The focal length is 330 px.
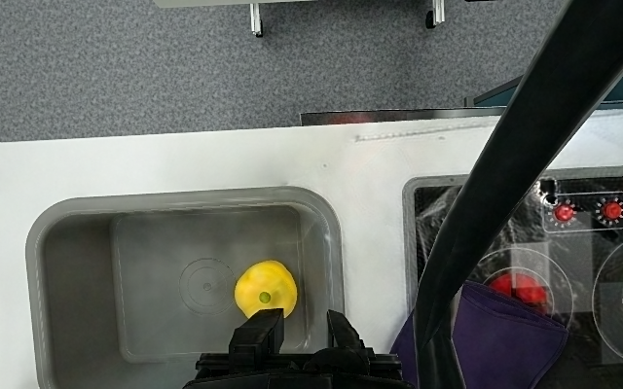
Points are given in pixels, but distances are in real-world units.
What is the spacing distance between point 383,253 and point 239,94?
72.9 cm

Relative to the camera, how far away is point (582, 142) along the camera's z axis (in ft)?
0.82

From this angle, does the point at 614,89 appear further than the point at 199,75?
No

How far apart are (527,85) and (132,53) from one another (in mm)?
1033

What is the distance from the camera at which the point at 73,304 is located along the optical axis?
0.28 meters

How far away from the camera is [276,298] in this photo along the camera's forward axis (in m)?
0.27

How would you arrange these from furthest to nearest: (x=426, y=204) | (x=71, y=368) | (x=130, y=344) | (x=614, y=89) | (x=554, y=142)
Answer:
1. (x=614, y=89)
2. (x=130, y=344)
3. (x=71, y=368)
4. (x=426, y=204)
5. (x=554, y=142)

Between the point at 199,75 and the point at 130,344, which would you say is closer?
the point at 130,344

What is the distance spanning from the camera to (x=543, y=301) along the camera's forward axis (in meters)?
0.25

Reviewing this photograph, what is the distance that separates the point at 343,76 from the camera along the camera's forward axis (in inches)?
34.16

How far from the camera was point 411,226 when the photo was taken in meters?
0.25

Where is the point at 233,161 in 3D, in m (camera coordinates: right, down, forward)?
(-0.060, -0.025, 0.252)

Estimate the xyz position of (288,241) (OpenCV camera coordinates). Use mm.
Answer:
(-22, 45, 318)

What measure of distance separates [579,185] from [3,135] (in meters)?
1.20

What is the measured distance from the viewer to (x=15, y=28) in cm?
86.0

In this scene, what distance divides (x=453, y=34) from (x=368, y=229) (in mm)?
821

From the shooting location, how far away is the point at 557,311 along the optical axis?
0.833 feet

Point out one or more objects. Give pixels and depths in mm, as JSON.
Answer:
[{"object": "yellow bell pepper", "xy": [272, 288], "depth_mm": 265}]
